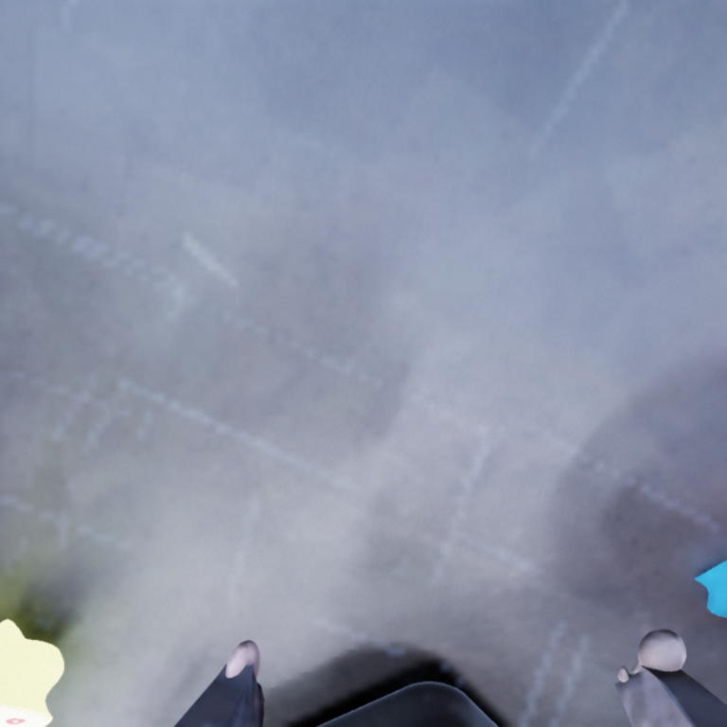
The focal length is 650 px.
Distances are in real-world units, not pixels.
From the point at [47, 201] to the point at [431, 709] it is 7 inches.
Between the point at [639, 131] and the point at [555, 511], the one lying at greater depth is the point at [555, 511].
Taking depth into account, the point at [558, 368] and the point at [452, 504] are 2 inches apart.
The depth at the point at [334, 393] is 7 inches.
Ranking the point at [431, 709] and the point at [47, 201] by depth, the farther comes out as the point at [431, 709].
